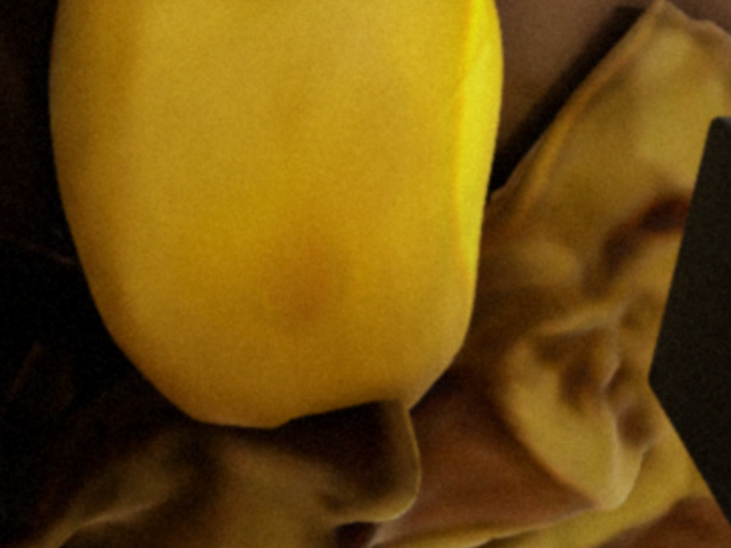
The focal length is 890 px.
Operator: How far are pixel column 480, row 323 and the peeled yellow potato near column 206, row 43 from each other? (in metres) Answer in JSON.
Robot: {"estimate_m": 0.063}
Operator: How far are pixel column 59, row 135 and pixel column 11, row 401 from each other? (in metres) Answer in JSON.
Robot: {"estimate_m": 0.052}
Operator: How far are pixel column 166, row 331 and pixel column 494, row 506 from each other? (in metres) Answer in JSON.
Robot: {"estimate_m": 0.069}
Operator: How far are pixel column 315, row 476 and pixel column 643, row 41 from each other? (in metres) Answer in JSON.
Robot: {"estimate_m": 0.069}
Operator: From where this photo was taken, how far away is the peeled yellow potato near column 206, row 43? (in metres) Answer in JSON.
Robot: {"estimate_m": 0.086}
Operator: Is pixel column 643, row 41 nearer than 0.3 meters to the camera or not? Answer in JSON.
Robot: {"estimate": true}
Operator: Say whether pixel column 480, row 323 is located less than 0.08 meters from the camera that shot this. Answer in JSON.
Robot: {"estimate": false}
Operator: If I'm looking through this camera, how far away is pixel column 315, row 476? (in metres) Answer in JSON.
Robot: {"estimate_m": 0.106}
